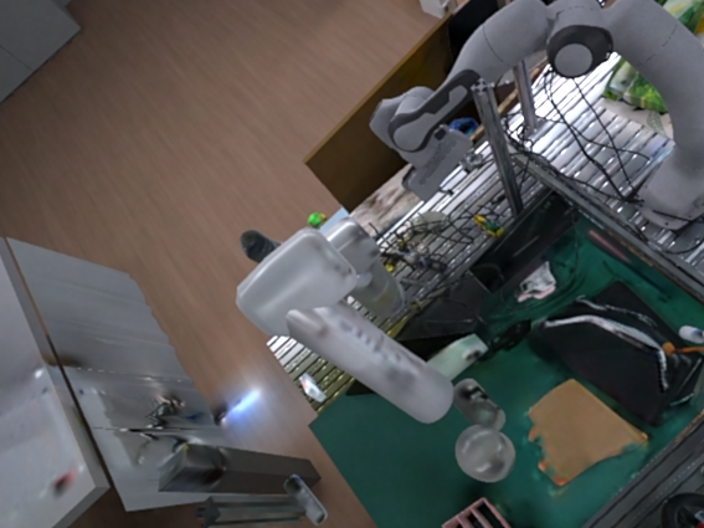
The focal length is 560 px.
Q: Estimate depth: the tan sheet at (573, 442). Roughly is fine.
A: Maybe 1.3 m.
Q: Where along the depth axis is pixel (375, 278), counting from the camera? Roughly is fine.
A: Somewhere near 1.4 m.
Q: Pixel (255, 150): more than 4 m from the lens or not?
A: No
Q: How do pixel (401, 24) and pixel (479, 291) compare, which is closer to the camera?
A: That's pixel (479, 291).
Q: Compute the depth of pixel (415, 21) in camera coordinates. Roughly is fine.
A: The depth is 3.0 m.
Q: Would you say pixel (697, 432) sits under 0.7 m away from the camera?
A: No
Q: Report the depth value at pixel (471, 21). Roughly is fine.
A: The depth is 1.9 m.
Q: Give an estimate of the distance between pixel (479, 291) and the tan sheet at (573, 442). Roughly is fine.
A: Roughly 0.5 m.
